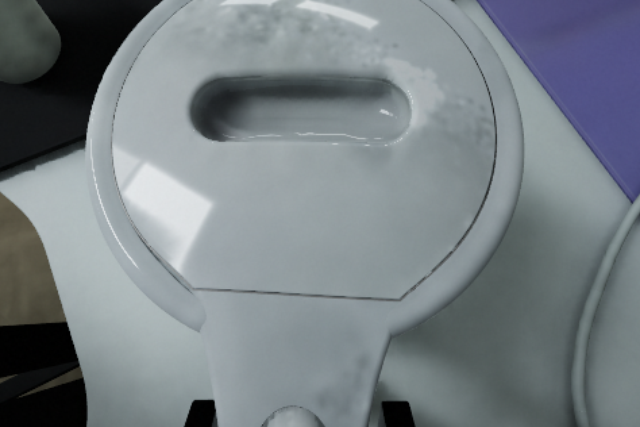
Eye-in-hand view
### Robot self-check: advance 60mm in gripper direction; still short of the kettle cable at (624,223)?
yes

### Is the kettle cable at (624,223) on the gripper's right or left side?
right

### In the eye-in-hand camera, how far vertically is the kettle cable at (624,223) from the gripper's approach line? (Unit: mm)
5mm up

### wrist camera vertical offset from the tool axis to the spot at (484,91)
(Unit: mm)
90mm up

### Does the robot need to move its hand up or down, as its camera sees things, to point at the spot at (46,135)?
up

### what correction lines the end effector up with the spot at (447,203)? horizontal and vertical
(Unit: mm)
37mm right, 64mm up

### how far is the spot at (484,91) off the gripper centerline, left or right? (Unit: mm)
50mm right

